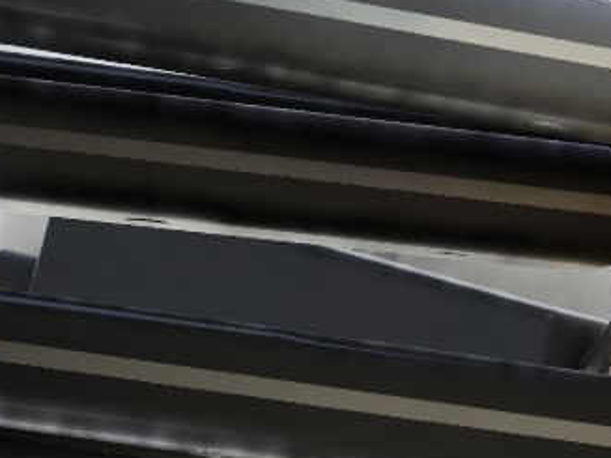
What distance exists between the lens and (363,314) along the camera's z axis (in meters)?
0.826

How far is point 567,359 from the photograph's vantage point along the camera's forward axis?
2.646 feet

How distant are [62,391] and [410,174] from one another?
61 millimetres

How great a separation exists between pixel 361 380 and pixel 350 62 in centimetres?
3.4

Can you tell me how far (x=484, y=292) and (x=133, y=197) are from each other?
25.3cm

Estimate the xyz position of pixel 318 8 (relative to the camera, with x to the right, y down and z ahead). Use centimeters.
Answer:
(0.1, -2.2, 54.4)

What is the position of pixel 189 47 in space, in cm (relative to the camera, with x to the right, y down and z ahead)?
(-1.2, -1.8, 54.3)

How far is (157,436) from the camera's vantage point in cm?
53.1

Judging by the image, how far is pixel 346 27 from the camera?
545 millimetres

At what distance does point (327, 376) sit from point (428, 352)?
12mm

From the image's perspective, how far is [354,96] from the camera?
56.0 centimetres

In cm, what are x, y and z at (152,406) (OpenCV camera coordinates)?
(-1.5, 1.8, 52.9)

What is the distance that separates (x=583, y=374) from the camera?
21.35 inches

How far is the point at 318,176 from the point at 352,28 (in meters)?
0.029

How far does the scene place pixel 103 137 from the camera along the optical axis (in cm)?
56.3

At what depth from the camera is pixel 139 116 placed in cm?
56.4

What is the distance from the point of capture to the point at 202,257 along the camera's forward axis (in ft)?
2.785
